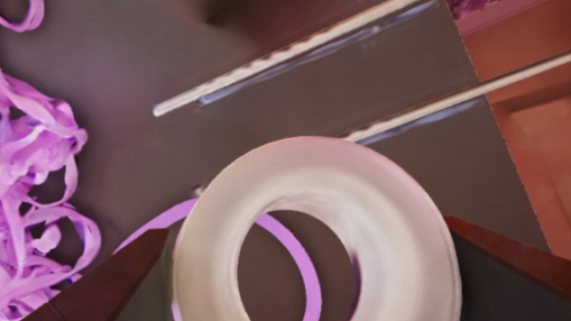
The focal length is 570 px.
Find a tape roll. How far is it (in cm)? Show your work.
Location: (384, 319)
Endpoints: (173, 264), (458, 264)
Apparent span = 458 − 173 = 285 px
Actual span ≈ 4.8 cm
Depth = focal length × actual span ÷ apparent span = 570 × 4.8 ÷ 285 = 9.6 cm
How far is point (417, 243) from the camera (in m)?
0.10
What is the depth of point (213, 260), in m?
0.10
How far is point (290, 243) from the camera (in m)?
0.29
